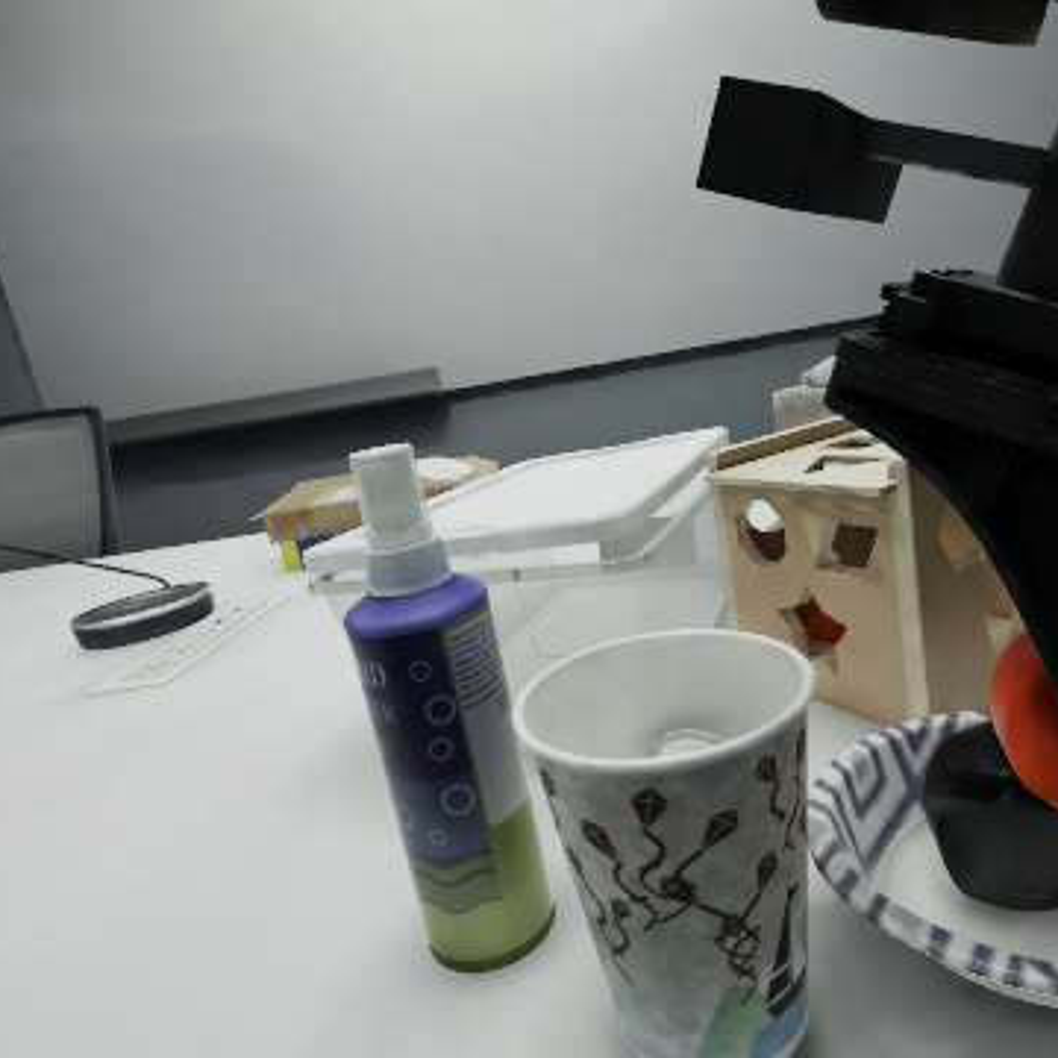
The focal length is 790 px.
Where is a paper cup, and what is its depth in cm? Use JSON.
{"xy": [659, 880], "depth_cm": 20.5}
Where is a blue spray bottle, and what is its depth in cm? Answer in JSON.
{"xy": [439, 674], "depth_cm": 26.3}
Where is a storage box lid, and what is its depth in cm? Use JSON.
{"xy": [601, 515], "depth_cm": 38.5}
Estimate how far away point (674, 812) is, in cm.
19.7
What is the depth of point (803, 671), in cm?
22.5
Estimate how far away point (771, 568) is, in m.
0.445
